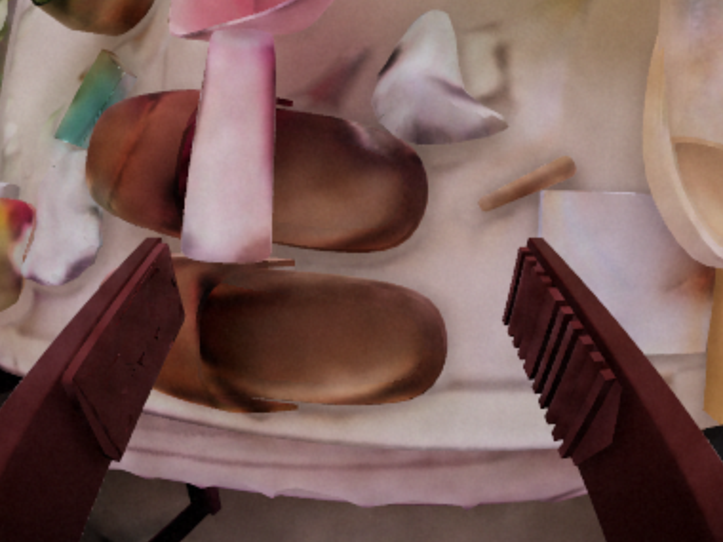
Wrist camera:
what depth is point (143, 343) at 2.9 in
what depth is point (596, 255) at 8.5 in
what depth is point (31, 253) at 12.1 in
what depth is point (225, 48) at 6.6 in
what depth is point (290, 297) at 10.2 in
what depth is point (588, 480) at 2.3 in
